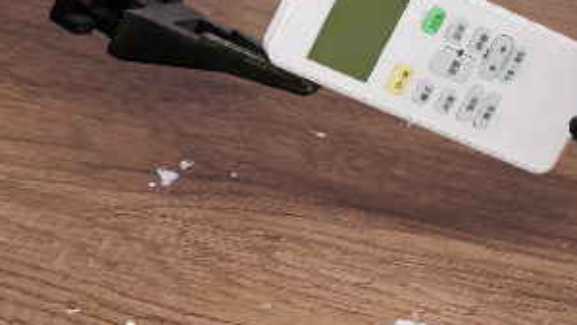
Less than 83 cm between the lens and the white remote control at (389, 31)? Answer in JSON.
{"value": true}

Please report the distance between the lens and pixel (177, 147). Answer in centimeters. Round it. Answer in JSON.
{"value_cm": 74}

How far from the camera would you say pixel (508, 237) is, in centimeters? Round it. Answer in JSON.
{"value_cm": 69}

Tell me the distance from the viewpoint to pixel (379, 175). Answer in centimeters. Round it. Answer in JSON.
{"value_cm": 73}

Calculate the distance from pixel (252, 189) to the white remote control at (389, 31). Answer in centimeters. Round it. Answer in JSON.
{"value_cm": 17}

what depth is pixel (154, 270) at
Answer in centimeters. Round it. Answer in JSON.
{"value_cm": 65}

